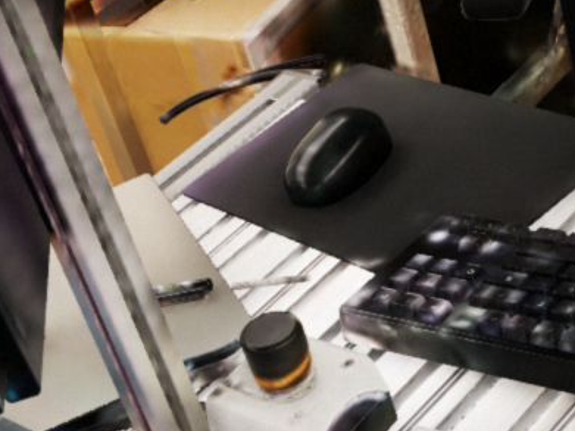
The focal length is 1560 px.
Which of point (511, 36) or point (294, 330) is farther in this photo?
point (511, 36)

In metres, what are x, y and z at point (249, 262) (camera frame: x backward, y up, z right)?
(-1.059, -0.032, -0.026)

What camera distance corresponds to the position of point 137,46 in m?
2.272

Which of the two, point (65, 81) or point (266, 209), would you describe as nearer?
point (65, 81)

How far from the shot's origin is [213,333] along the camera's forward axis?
3.194ft

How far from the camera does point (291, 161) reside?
3.587 feet

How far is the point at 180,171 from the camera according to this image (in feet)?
3.887

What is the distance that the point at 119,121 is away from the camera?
7.709 feet

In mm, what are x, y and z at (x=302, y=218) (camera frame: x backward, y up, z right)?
(-1079, -2, 10)

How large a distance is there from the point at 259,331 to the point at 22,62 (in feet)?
0.656

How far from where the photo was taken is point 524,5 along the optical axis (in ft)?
4.560

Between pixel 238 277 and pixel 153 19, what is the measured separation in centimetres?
128.4

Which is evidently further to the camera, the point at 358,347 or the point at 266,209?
the point at 266,209

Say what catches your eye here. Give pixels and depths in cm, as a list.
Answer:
- mouse (343,159): 107.9 cm
- stop switch box (328,414): 84.0 cm

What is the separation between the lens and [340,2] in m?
2.317

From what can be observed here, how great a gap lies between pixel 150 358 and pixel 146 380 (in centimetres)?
1.6

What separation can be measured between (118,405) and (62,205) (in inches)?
8.26

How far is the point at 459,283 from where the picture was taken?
0.930 meters
